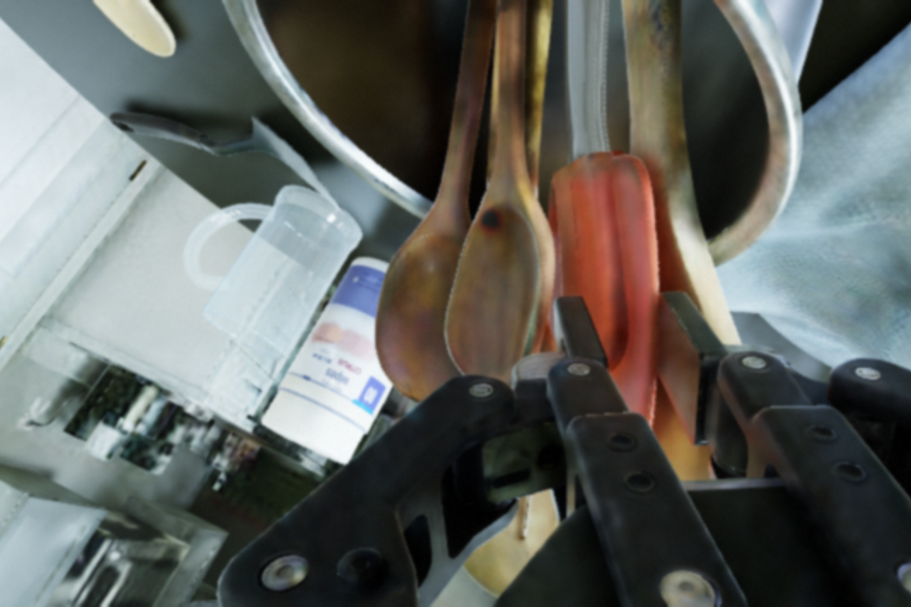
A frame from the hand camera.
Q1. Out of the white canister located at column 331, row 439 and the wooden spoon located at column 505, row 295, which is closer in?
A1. Pretty sure it's the wooden spoon.

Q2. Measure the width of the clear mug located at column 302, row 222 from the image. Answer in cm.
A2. About 13.3 cm, judging by the image.

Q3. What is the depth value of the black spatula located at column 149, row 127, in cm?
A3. It's about 64.9 cm away.

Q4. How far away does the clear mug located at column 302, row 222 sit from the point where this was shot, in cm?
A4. 63.8 cm or so.

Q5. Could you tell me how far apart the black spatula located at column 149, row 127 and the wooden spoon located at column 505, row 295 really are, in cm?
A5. About 59.0 cm apart.

